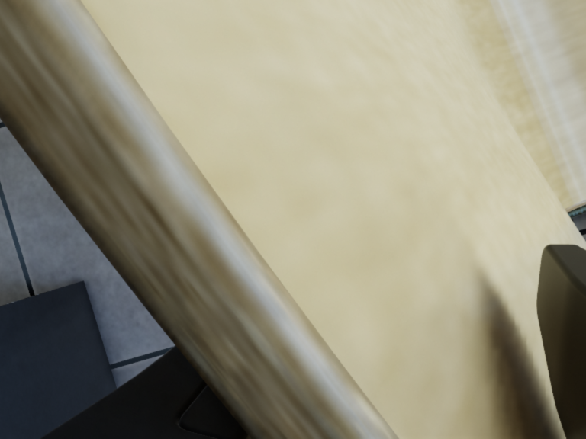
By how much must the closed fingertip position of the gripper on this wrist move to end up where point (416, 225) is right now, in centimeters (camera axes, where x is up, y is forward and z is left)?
(0.8, -1.6, 0.2)

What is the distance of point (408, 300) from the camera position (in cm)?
7.6

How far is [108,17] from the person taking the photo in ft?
0.169

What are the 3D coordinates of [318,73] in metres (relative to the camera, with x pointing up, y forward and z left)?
(0.016, 0.091, -0.003)

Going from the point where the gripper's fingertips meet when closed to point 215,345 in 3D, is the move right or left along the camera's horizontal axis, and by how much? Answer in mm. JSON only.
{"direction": "left", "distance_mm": 22}

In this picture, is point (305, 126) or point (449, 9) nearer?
point (305, 126)

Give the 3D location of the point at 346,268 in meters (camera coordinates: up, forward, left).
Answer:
(-0.004, 0.066, -0.004)

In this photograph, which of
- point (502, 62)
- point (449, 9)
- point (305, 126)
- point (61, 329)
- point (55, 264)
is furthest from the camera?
point (55, 264)

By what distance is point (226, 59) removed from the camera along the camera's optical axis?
2.62 inches

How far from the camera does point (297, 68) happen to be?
3.32 inches

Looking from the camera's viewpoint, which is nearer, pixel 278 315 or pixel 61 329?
pixel 278 315

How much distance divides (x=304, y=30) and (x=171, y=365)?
0.044 meters

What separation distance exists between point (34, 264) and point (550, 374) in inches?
35.04

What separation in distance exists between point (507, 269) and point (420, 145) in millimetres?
25

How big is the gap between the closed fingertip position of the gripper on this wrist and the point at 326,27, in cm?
3.6

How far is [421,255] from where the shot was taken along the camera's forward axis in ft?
0.289

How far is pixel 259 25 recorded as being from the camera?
80 mm

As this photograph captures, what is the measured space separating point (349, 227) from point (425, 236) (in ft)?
0.080

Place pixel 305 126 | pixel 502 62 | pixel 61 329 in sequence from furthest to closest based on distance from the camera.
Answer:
1. pixel 61 329
2. pixel 502 62
3. pixel 305 126

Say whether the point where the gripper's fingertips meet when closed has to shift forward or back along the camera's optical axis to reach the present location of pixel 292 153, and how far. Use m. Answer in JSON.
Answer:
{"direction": "back", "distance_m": 0.040}

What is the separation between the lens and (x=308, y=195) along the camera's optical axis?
2.64 inches

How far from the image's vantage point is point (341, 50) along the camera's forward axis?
0.354ft

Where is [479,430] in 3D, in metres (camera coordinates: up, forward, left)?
(-0.020, 0.074, -0.017)

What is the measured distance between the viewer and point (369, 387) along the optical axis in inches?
2.27

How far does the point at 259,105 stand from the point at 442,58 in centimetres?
14.6

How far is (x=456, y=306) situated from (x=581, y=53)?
0.378 metres
